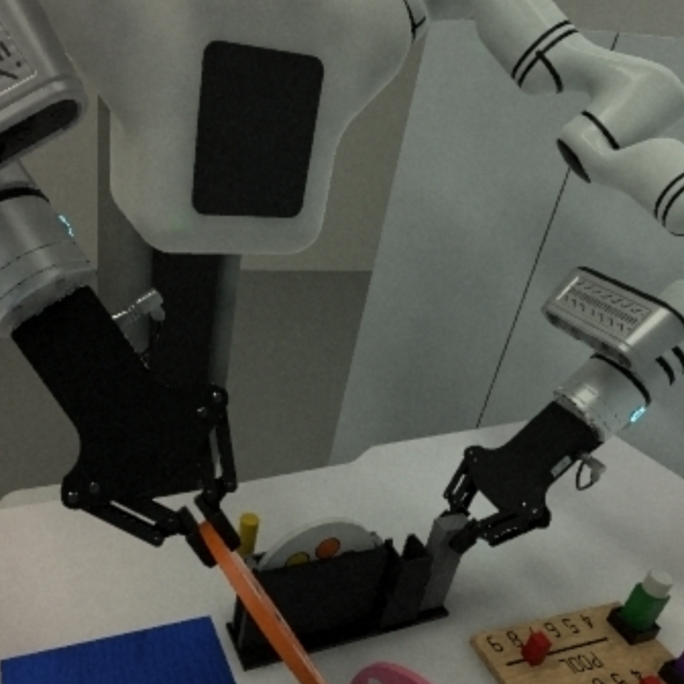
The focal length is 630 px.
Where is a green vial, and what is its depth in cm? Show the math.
Pixel: (634, 611)
Endpoints: (631, 626), (665, 572)
Size in pixels = sqrt((665 - 631)^2 + (626 - 572)^2) = 64 px
Real size: about 5.7 cm
Distance from the camera = focal length * real size / size in pixels = 630 * 5.7 / 64 = 56.1 cm
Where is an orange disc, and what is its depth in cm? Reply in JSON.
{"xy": [267, 625], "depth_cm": 25.8}
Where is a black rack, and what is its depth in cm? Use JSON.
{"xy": [373, 581], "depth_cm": 51.5}
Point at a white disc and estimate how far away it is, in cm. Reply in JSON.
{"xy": [318, 544], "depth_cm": 47.5}
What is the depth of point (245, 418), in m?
2.248
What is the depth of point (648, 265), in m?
0.860
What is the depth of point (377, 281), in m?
1.371
